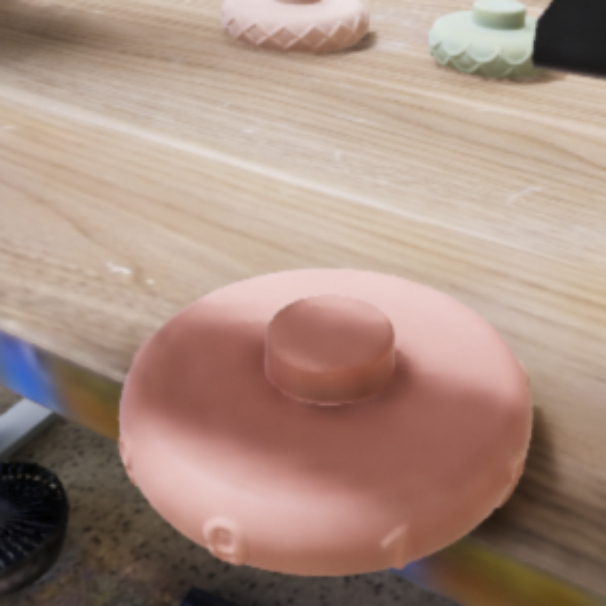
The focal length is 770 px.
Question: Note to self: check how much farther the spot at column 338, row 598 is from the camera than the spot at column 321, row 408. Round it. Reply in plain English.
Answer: 96cm farther.

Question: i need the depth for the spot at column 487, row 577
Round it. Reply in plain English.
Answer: I'd say 15cm.

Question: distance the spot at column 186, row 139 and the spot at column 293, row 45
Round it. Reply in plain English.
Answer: About 11cm apart.

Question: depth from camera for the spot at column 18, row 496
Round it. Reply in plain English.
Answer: Roughly 118cm from the viewpoint.

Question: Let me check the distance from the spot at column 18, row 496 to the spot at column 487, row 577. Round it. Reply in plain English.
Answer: About 115cm.

